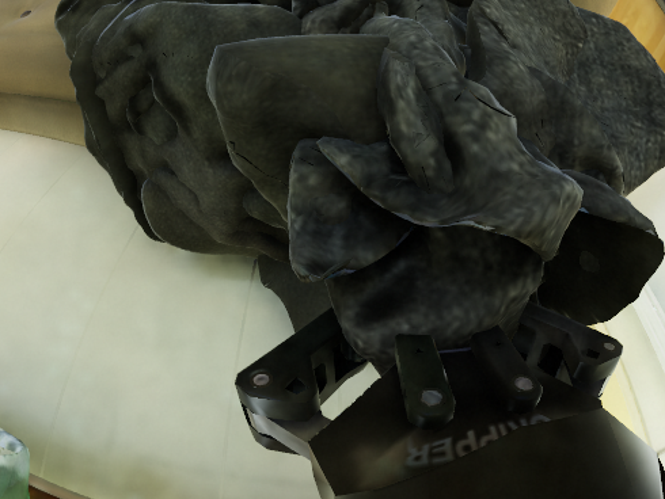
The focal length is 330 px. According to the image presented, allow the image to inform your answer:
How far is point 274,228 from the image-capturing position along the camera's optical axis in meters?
0.230

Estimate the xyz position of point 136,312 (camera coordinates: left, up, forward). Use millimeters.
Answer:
(153, -48, 219)

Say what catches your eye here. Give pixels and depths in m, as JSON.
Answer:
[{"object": "dark grey blanket", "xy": [436, 126], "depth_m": 0.088}]

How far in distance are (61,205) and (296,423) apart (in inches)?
12.96

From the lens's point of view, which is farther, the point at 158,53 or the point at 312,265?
the point at 158,53

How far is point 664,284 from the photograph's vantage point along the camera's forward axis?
722 mm

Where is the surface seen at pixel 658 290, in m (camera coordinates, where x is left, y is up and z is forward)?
(-1.171, -0.143, 0.740)

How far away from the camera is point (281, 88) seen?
0.096 m

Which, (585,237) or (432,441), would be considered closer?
(432,441)

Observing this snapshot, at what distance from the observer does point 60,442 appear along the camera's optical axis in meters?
0.131

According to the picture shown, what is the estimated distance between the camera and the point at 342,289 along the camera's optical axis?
113 millimetres

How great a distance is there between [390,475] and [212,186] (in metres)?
0.171

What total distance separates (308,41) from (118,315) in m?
0.230

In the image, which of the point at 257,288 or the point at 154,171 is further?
the point at 257,288

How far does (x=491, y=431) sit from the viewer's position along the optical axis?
0.204 feet

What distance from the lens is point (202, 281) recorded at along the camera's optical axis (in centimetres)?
26.3

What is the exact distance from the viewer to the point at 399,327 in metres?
0.094
